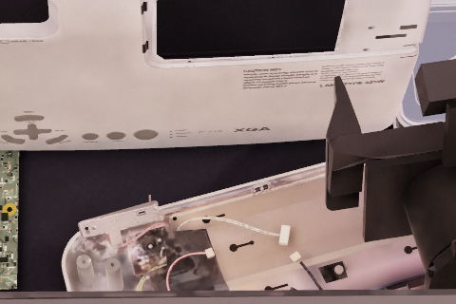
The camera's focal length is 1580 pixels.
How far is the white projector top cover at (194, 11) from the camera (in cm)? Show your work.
Physical size ≈ 24.3 cm
Opposite edges: (49, 16), (430, 5)
Size in the image = sqrt((430 - 49)^2 + (16 - 5)^2) = 381 px
Distance from the camera = focal length * physical size / size in the image = 1580 * 24.3 / 381 = 100.8 cm
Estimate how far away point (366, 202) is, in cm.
91.1
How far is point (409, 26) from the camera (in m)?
1.041
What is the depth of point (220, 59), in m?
1.047
